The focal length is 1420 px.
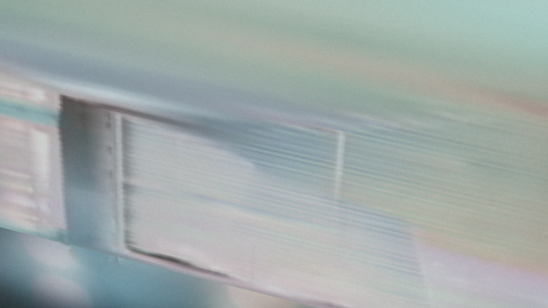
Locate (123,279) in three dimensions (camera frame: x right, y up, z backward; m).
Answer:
(-0.448, -0.374, -4.225)

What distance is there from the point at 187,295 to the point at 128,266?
0.197 m

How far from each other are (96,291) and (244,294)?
1.608 feet

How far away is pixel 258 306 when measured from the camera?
4105 mm

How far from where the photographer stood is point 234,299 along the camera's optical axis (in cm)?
412.1

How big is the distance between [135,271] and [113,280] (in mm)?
91

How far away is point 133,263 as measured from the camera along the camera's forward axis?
417.8cm

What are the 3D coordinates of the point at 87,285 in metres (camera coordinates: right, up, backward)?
(-0.566, -0.399, -4.290)

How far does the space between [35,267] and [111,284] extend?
255 mm

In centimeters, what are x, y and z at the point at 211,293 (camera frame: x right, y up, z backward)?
(-18.3, -40.8, -413.9)

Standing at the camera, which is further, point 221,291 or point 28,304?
point 28,304

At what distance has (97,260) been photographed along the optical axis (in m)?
4.221

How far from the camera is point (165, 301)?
4.216 m

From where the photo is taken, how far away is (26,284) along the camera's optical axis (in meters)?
4.374

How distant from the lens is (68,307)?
436.8 centimetres

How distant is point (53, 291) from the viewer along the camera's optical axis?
4.351 meters

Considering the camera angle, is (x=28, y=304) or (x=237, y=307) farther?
(x=28, y=304)

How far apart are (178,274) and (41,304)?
52.4 centimetres

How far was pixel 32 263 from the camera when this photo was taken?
4317mm

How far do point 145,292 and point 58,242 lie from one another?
302 millimetres
